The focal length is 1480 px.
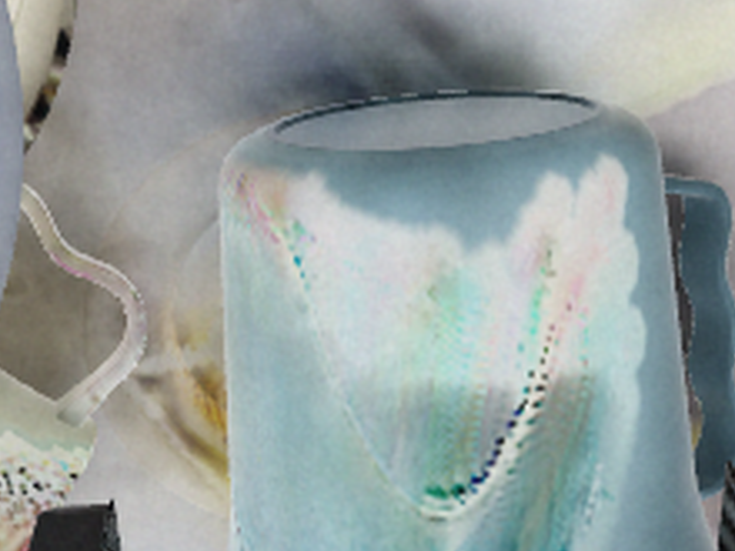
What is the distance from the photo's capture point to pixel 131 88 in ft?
0.849

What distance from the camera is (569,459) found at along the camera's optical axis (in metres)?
0.210

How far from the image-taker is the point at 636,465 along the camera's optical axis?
0.712ft

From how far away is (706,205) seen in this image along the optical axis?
0.880 ft

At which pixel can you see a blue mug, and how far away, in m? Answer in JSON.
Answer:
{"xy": [389, 525], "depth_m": 0.211}

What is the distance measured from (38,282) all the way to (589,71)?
0.354ft

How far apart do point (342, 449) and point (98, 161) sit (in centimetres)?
8.2

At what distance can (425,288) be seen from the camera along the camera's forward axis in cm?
20.2

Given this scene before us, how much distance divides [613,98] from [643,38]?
12mm

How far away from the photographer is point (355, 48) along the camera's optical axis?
0.260 m

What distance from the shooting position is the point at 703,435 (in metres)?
0.286

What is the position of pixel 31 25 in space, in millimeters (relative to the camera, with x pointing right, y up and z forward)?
(-41, 31, 179)

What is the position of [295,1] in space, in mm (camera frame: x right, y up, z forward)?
(-13, 48, 256)

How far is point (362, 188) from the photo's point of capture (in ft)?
0.665

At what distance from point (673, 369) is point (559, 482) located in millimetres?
29
